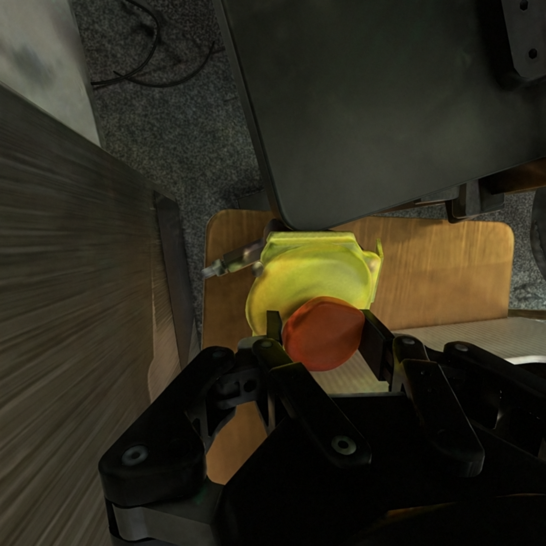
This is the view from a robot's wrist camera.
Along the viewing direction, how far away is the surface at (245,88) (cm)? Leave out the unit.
16.9
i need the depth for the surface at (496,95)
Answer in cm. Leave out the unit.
18.0
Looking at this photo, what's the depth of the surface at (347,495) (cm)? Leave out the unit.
6.3
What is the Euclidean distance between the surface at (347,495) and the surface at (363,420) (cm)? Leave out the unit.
2.4
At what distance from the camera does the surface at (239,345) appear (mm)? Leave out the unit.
130
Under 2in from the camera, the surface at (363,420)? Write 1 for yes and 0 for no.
0
